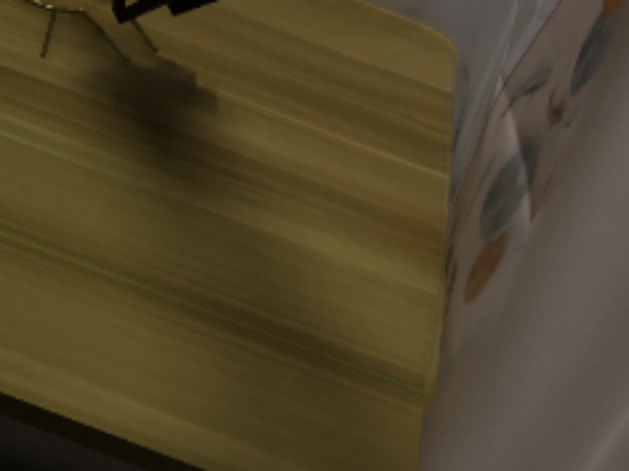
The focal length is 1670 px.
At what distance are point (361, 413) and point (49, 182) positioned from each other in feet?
0.956

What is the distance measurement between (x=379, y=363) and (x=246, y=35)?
0.422 m

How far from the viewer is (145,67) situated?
1412mm

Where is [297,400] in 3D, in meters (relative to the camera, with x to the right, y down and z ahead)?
(-0.012, 0.114, 1.150)

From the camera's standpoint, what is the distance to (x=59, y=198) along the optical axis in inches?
48.28

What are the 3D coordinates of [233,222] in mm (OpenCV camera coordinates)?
(-63, -10, 1286)

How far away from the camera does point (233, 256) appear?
4.105 feet

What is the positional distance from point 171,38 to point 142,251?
0.313 metres

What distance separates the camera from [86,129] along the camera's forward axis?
1309 millimetres

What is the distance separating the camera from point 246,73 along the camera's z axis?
1468 millimetres

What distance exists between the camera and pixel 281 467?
109.2 centimetres

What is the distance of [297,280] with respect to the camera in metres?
1.258

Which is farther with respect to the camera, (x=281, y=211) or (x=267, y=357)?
(x=281, y=211)

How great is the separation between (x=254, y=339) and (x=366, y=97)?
0.395 meters

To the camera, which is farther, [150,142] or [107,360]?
[150,142]

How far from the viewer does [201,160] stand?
1.335 m

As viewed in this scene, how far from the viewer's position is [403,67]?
62.34 inches

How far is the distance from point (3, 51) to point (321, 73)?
308 millimetres

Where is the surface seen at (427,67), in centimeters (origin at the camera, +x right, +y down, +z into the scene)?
(10.7, -15.9, 160.1)

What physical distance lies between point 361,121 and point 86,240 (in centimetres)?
36.1

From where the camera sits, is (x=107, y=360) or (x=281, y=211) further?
(x=281, y=211)
